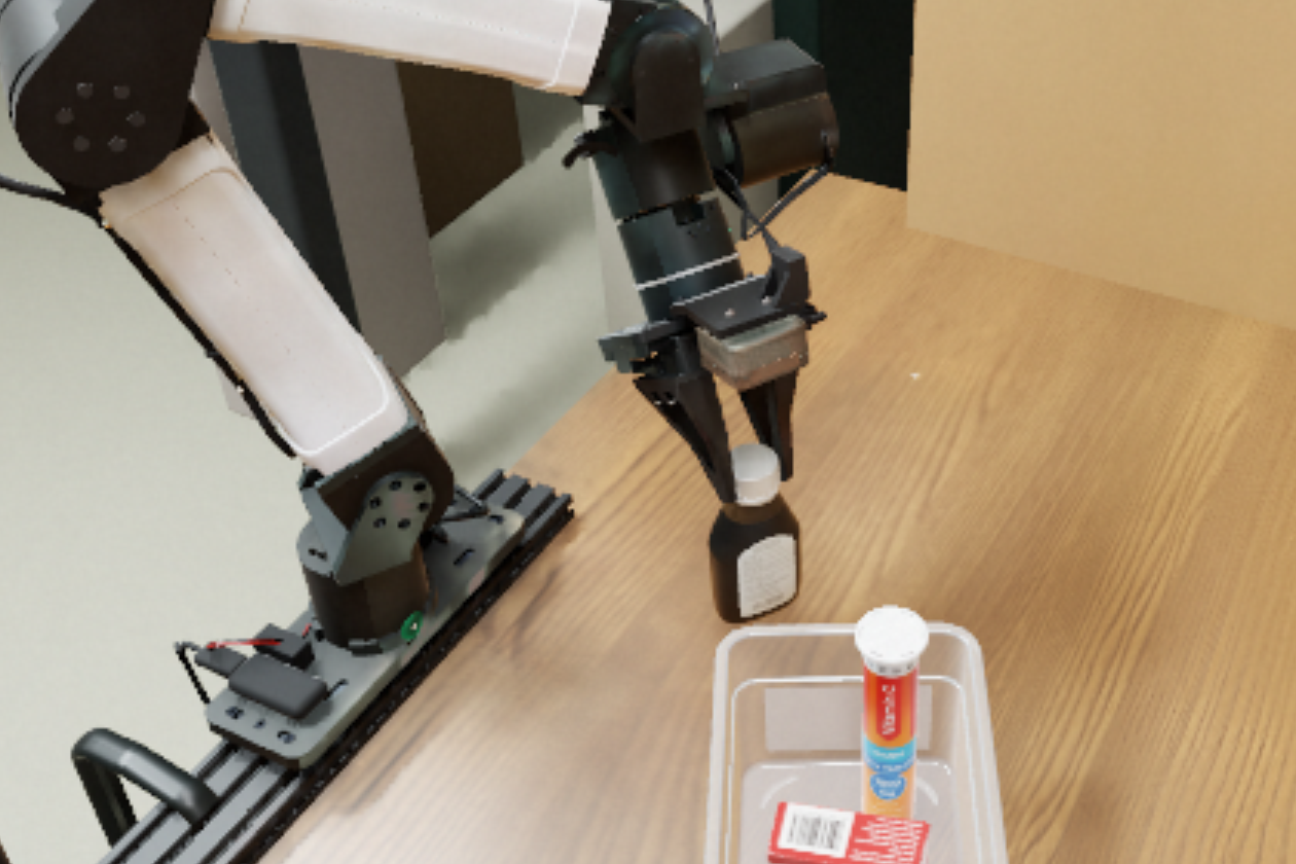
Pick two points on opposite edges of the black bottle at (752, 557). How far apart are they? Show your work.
Actual span ≈ 5.2 cm
Opposite edges: (710, 561), (801, 554)
Span in the image = sqrt((801 - 710)^2 + (561 - 554)^2) = 91 px
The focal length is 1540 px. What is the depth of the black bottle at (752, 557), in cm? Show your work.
Distance from the camera = focal length * actual span / span in the image = 1540 * 5.2 / 91 = 88.0 cm
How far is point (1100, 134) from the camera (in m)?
1.161
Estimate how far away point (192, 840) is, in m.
0.776
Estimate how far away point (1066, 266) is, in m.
1.232
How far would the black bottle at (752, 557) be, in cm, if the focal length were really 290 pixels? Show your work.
Distance from the camera = focal length * actual span / span in the image = 290 * 5.2 / 91 = 16.6 cm
